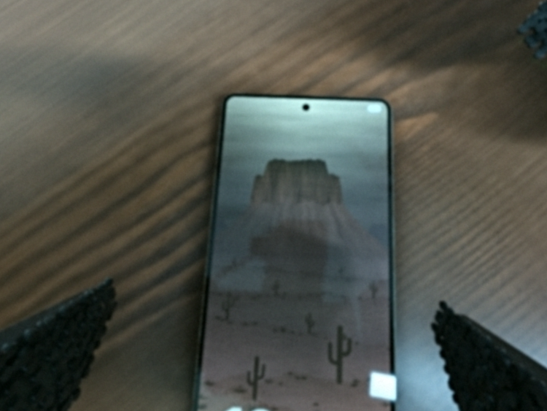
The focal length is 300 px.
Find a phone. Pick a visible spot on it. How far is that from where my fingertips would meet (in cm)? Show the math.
Where the fingertips would meet: at (275, 304), depth ≈ 9.4 cm
Phone: at (265, 398), depth ≈ 11.5 cm
Forward = object depth - fingertip depth = 11.5 - 9.4 = 2.1 cm
Right of the fingertips ≈ -0.4 cm
Down from the fingertips ≈ 4.4 cm
Total distance = sqrt(forward^2 + right^2 + down^2) = sqrt(2.1^2 + (-0.4)^2 + 4.4^2) = 4.9 cm
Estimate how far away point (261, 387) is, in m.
0.12
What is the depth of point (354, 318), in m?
0.12
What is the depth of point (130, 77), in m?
0.15
